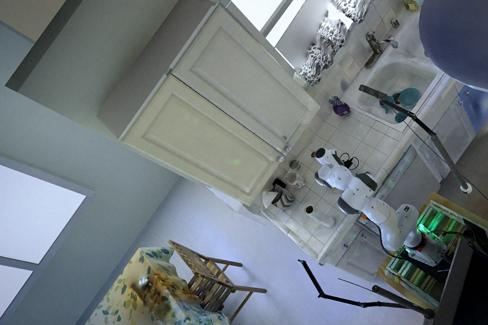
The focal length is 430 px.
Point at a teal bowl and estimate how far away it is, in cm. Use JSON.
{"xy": [409, 94], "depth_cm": 293.9}
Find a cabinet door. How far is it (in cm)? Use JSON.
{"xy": [196, 134], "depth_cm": 199.4}
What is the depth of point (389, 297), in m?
1.839
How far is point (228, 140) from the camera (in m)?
2.131
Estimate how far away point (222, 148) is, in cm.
212.9
